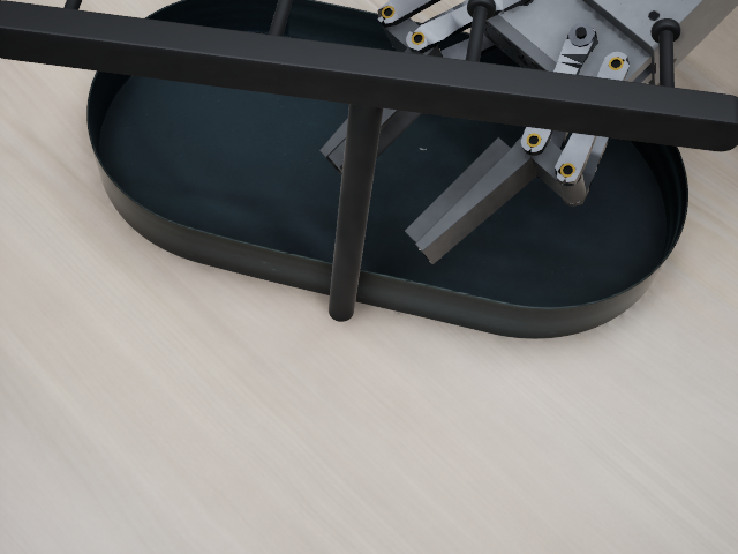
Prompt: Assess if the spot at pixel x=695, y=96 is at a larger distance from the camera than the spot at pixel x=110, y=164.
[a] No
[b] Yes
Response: a

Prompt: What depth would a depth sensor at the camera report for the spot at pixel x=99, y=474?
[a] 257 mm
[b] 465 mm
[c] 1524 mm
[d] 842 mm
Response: b

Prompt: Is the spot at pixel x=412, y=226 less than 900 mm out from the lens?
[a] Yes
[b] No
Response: a

